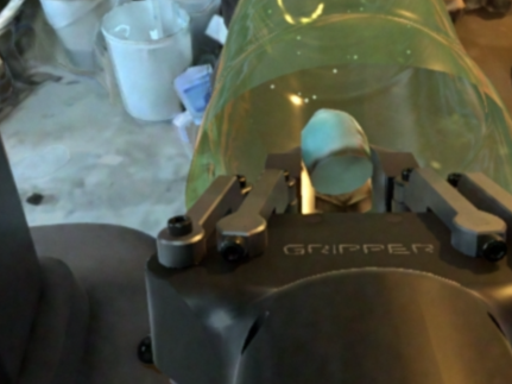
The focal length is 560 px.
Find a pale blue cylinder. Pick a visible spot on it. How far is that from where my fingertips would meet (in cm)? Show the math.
Where the fingertips would meet: at (334, 149), depth ≈ 23.3 cm
Pale blue cylinder: at (329, 167), depth ≈ 20.7 cm
Ahead = object depth − fingertip depth = 20.7 − 23.3 = -2.6 cm
Right of the fingertips ≈ -0.4 cm
Down from the fingertips ≈ 0.6 cm
Total distance = √(ahead² + right² + down²) = √((-2.6)² + (-0.4)² + 0.6²) = 2.7 cm
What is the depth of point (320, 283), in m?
0.09
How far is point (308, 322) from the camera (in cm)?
8.1
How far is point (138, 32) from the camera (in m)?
1.59
